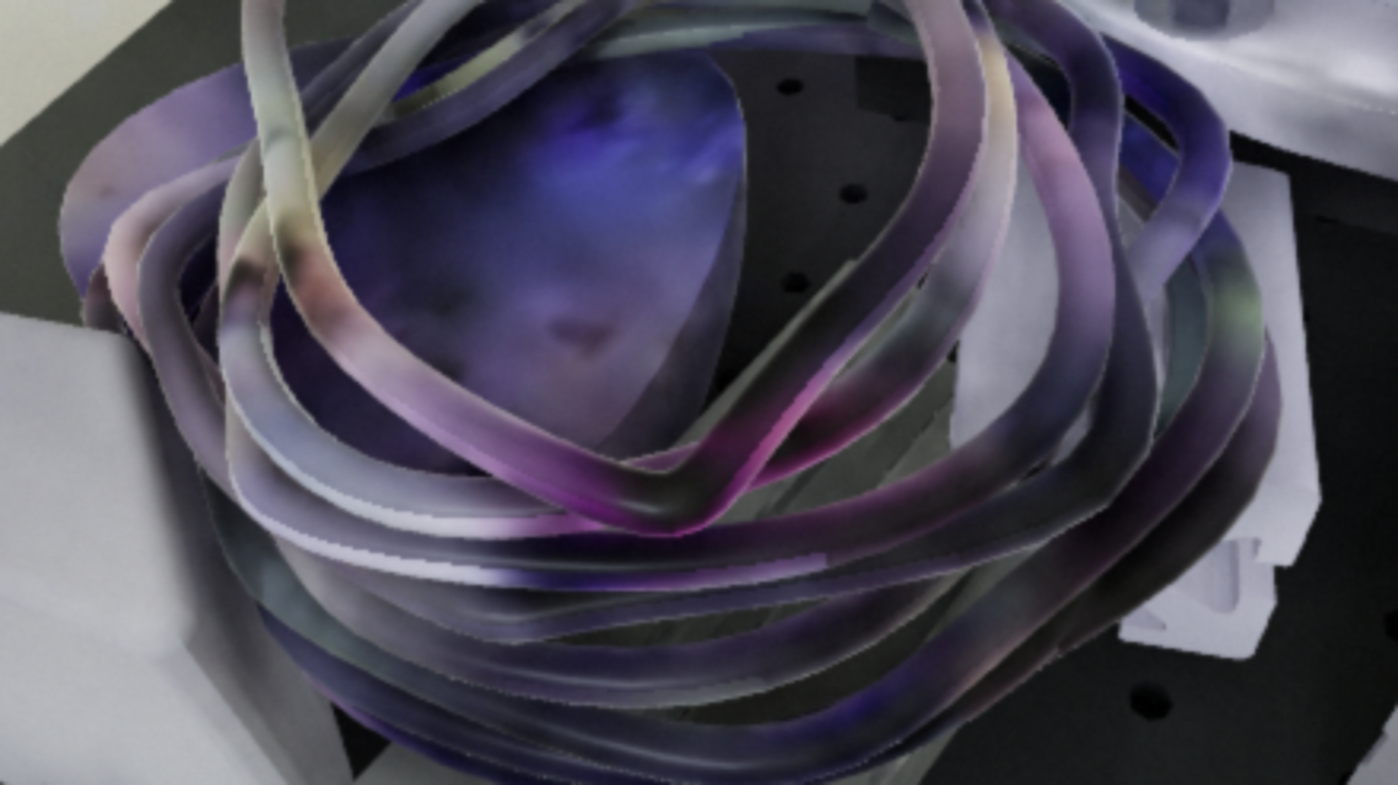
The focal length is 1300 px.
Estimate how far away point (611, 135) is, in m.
0.203
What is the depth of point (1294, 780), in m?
0.166
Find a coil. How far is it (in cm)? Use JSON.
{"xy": [398, 551], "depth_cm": 12.3}
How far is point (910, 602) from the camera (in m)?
0.122
